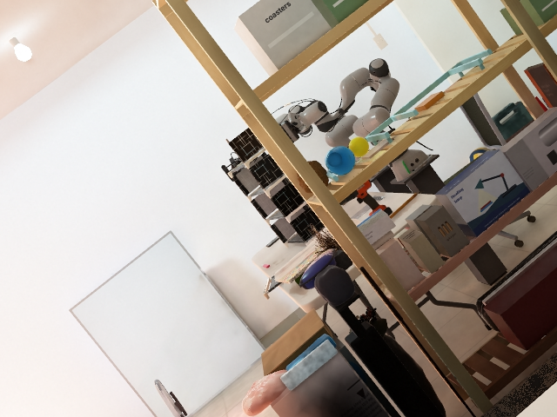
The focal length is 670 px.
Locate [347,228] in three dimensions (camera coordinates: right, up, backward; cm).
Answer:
(24.7, -7.3, -239.2)

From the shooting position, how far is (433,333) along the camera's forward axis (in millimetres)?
2458

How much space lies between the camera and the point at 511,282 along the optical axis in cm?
270.3

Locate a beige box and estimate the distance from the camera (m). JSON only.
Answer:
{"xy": [418, 240], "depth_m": 2.458}

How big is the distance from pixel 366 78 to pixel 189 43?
4.442ft

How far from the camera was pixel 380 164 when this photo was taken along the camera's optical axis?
242.0 centimetres

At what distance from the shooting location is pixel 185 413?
2398mm

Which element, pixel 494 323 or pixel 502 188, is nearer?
pixel 502 188

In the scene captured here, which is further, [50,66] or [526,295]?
[50,66]

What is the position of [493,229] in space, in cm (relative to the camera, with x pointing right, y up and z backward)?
(80.4, -8.0, -249.6)

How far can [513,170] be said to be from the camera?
2505mm

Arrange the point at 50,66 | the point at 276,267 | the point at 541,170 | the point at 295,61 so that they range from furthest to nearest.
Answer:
the point at 50,66 → the point at 276,267 → the point at 541,170 → the point at 295,61

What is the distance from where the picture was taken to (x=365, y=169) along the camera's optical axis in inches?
94.99

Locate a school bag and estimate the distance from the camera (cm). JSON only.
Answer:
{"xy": [326, 264], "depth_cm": 250.7}

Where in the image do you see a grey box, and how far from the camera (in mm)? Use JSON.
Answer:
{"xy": [445, 239], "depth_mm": 2476}

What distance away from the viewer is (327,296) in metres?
2.407

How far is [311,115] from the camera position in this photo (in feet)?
11.627

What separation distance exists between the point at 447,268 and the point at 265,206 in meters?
1.727

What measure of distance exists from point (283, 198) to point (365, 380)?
4.547 feet

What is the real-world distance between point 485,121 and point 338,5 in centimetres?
183.5
